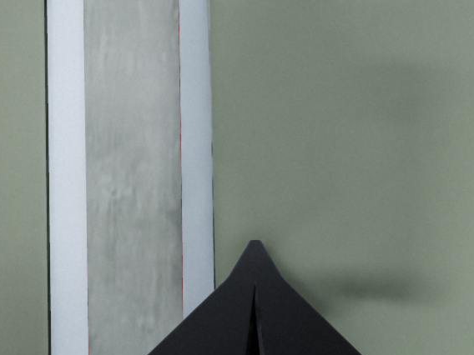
### Identify whether pixel column 325, row 194 is left or right of the gripper in the image.
right

### Pixel column 307, row 43 — how much sideways and how much up or down to line up?
right 2.2 centimetres, then up 7.0 centimetres

### how far from pixel column 218, row 59 are the gripper tips right now
roughly 8.2 centimetres

### How much farther forward along the gripper's axis is pixel column 307, row 43 than the fingertips?
roughly 4.8 centimetres

